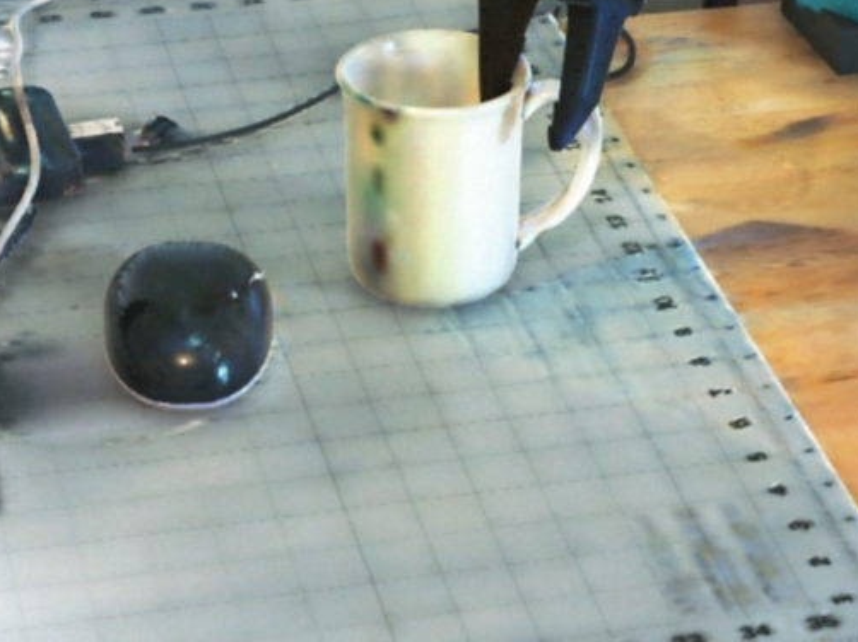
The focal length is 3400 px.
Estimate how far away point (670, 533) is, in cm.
128.1
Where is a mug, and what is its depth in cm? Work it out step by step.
Position in the image: (411, 132)
Edges: (464, 32), (481, 298)
Apparent span = sqrt((481 - 464)**2 + (298 - 32)**2) = 267 px
Real span ~ 11.4 cm
Depth = focal length * real span / apparent span = 3400 * 11.4 / 267 = 145.2 cm
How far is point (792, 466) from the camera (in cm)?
132.6
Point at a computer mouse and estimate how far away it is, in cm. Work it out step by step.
Position in the image: (193, 308)
Edges: (102, 325), (275, 325)
Apparent span = 275 - 102 = 173 px
Real span ~ 6.9 cm
Depth = focal length * real span / apparent span = 3400 * 6.9 / 173 = 135.6 cm
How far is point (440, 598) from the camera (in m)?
1.237
